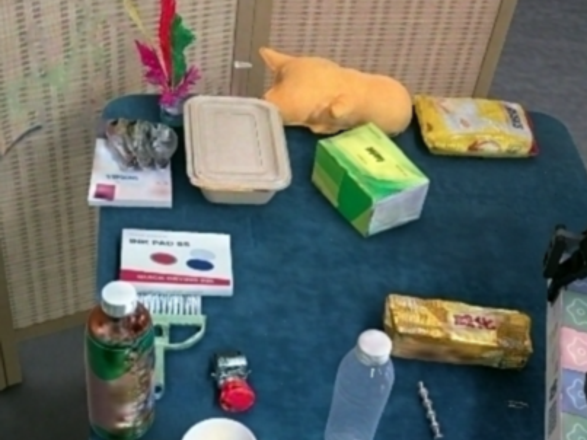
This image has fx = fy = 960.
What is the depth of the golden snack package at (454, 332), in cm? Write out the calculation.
True span ≈ 17.6 cm
Edge pixels: (383, 324), (531, 341)
Span in pixels = √((531 - 383)² + (341 - 324)²) = 149 px
Distance from the camera = focal length · true span / span in pixels = 960 · 17.6 / 149 = 113.4 cm
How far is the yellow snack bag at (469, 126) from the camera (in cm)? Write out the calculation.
True span ≈ 17.0 cm
Edge pixels: (419, 124), (532, 130)
Span in pixels = √((532 - 419)² + (130 - 124)²) = 113 px
Distance from the camera = focal length · true span / span in pixels = 960 · 17.0 / 113 = 144.4 cm
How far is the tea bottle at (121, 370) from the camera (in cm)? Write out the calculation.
True span ≈ 6.5 cm
Edge pixels: (86, 370), (155, 370)
Span in pixels = 155 - 86 = 69 px
Distance from the camera = focal length · true span / span in pixels = 960 · 6.5 / 69 = 90.4 cm
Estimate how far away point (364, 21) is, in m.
1.697
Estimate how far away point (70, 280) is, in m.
1.865
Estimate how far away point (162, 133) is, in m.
1.308
